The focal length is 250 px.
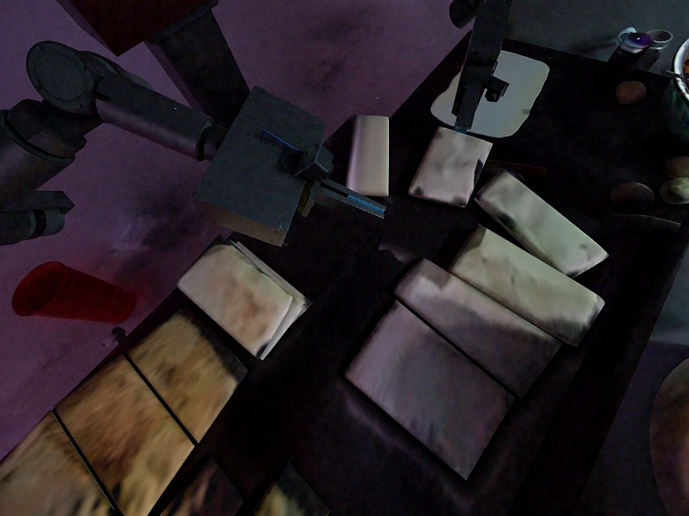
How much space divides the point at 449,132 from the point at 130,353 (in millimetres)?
618

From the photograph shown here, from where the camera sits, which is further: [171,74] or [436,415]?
[171,74]

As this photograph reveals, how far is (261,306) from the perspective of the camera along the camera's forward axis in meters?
0.330

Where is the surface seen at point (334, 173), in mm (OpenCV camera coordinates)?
(-18, -154, 460)

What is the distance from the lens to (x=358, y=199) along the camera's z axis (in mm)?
282

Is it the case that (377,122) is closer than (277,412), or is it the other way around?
(277,412)

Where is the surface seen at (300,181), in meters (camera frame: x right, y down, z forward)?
(-0.044, -0.075, 0.249)

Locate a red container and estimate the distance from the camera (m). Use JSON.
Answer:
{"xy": [43, 289], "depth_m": 1.349}

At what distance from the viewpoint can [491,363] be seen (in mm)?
297

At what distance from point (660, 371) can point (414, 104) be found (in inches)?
28.53

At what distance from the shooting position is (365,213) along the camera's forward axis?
0.284m

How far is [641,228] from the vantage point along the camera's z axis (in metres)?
0.429

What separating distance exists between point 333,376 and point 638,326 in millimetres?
352

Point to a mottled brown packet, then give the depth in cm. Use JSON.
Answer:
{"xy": [182, 350], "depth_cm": 35.8}

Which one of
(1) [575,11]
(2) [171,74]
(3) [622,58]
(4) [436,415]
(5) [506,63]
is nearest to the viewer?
(4) [436,415]

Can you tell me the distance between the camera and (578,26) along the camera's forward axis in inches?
34.55

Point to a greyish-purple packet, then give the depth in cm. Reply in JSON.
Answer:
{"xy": [452, 422], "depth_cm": 27.9}

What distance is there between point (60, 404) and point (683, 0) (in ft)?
5.535

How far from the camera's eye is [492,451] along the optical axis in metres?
0.275

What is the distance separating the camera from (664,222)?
1.411 ft
